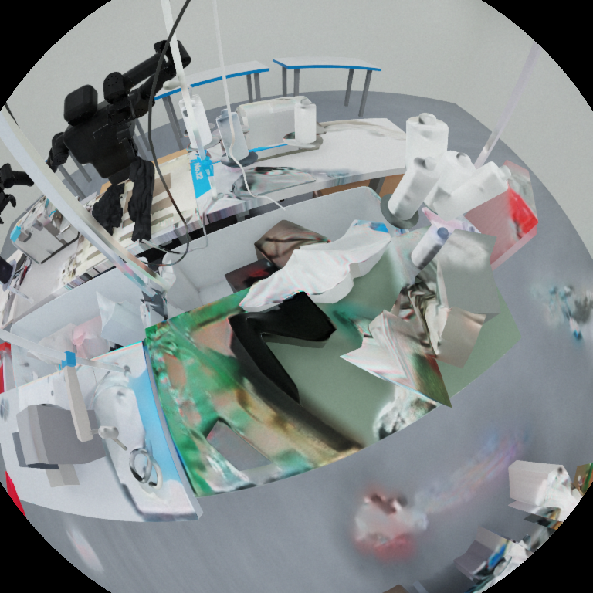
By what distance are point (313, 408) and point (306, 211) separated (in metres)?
0.728

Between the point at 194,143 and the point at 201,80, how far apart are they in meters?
1.888

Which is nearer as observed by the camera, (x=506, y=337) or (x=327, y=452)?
(x=327, y=452)

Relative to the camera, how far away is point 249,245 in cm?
96.7

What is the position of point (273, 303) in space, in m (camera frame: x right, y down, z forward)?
(-0.060, 0.017, 0.629)

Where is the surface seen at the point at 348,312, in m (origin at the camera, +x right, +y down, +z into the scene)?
(0.142, 0.043, 0.645)

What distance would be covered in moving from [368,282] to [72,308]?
1252 millimetres

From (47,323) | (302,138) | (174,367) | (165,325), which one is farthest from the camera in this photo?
(47,323)

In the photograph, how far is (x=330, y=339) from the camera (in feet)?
2.022

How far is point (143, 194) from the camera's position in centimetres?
71.7

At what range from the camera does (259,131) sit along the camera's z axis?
785 millimetres

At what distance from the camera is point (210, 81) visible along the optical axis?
1553 millimetres

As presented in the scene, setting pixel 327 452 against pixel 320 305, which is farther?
pixel 320 305

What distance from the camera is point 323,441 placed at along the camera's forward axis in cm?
51.7

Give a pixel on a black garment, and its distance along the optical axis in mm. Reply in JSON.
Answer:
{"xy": [143, 198], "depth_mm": 715}

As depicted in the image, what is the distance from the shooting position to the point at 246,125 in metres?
0.742

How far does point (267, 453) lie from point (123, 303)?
0.747m

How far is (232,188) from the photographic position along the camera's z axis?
82.8 cm

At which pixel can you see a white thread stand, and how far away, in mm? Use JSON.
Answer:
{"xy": [208, 169], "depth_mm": 687}
